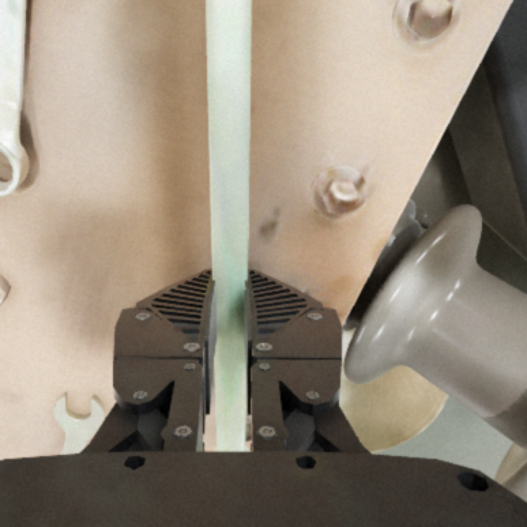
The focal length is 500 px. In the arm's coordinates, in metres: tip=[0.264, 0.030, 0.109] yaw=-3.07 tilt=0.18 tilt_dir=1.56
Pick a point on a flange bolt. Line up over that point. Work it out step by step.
Flange bolt: pixel (342, 192)
Where the gripper would land: (232, 264)
Error right in the picture ≈ 0.047 m
Error up in the picture ≈ 0.038 m
Picture right, in the arm's axes = (cos(yaw), sin(yaw)) = (cos(-3.07), sin(-3.07)) = (-0.997, -0.072)
Picture up, in the arm's axes = (-sin(yaw), cos(yaw)) = (0.072, -0.997)
Move = error right × picture right + error up × picture up = 0.047 × (-0.997, -0.072) + 0.038 × (0.072, -0.997) = (-0.044, -0.041) m
New position = tip + move = (0.264, 0.030) + (-0.044, -0.041) = (0.220, -0.011) m
Length of the move = √((-0.044)² + (-0.041)²) = 0.060 m
Lined up before the move (within 0.02 m)? 0.060 ≥ 0.02, so no
